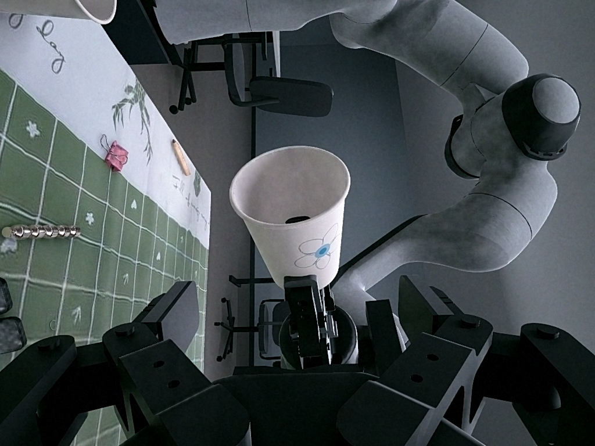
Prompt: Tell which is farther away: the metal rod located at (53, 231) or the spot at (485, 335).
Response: The metal rod located at (53, 231).

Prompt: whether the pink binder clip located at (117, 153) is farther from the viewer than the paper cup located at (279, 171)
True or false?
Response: True.

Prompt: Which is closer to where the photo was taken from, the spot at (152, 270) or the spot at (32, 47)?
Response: The spot at (32, 47).

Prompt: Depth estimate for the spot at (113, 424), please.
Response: 402 millimetres.

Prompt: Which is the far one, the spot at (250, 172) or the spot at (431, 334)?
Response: The spot at (250, 172).

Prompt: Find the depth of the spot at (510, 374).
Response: 95 millimetres.

